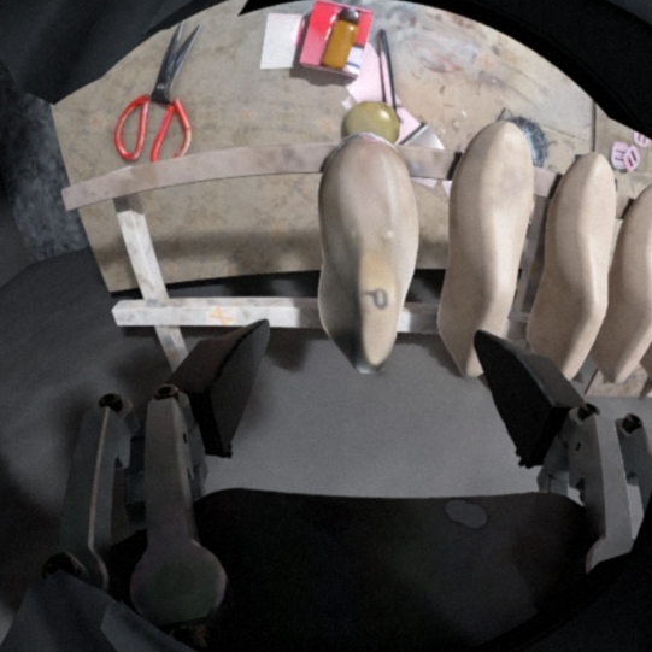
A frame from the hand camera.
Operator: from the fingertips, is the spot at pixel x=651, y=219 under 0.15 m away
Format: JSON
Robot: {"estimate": false}
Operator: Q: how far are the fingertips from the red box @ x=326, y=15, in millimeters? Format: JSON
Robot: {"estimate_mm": 412}
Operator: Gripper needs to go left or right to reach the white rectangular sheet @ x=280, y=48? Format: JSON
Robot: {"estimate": "left"}
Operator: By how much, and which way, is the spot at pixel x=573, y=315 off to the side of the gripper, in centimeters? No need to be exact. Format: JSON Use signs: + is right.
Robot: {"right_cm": 17}
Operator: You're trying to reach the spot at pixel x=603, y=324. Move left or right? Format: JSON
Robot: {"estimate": "right"}
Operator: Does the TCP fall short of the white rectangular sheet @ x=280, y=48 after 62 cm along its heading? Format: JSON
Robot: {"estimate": false}
